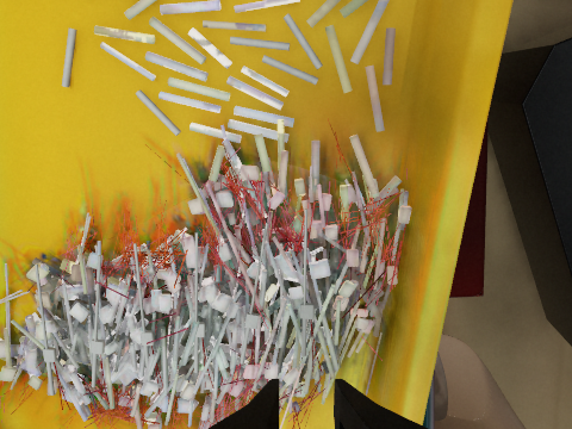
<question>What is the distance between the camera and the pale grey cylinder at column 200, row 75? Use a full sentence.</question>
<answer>The pale grey cylinder at column 200, row 75 lies at roughly 0.219 meters from the camera.</answer>
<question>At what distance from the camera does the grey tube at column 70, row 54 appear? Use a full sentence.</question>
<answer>The distance between the lens and the grey tube at column 70, row 54 is 0.222 meters.</answer>
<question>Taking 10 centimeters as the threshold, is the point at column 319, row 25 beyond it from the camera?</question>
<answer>yep</answer>
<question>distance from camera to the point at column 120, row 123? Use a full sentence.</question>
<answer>Along the camera's viewing axis, the point at column 120, row 123 is 0.232 meters out.</answer>
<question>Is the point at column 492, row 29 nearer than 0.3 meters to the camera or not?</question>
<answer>yep</answer>
